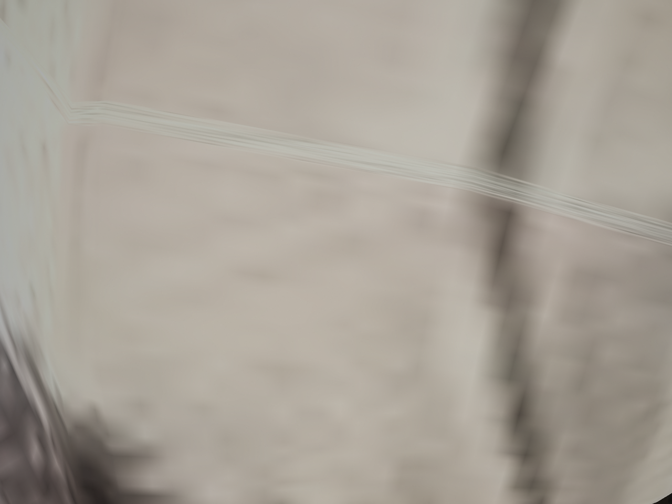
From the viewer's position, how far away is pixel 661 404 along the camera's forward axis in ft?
0.165

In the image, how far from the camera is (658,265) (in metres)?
0.042

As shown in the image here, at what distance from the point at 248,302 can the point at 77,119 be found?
0.013m

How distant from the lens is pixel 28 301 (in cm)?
3.6

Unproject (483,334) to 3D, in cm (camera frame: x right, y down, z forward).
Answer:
(0.9, 0.5, 4.3)

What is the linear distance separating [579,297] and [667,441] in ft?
0.062

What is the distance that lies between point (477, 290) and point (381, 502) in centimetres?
1.8

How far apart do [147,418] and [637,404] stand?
0.032 meters

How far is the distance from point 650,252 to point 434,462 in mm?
19

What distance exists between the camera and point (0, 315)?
0.036 meters

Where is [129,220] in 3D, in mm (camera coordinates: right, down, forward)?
(-10, -2, 37)

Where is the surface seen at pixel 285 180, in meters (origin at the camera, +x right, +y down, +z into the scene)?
(-0.002, -0.004, 0.036)

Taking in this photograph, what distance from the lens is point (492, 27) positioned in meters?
0.032

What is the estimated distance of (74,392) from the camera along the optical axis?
0.130 ft

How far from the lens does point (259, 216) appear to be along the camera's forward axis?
0.122ft

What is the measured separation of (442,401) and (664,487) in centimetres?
2.6

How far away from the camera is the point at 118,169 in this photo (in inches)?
1.39

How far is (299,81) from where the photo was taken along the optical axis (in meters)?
0.033
